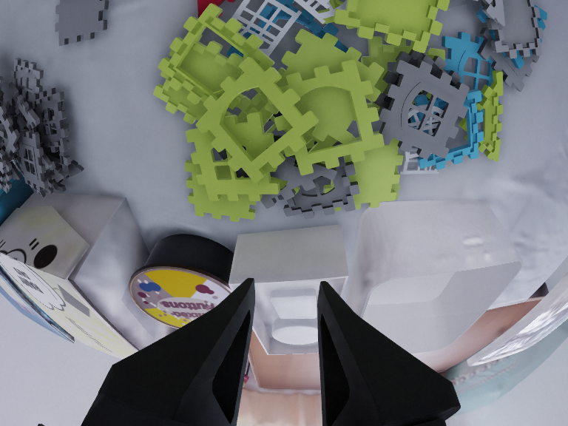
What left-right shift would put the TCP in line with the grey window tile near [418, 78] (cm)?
6.8 right
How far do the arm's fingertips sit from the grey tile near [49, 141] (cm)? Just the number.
22.3
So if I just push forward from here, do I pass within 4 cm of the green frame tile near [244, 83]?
No.
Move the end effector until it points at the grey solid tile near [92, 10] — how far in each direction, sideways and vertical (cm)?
12.6 left, 16.0 up
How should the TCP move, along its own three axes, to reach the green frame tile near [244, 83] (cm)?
2.3 left, 9.0 up, 4.2 forward
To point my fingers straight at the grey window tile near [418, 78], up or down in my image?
up
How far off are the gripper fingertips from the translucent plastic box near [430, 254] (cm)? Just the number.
10.5
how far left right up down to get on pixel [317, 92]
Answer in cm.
1.4 right, 8.6 up
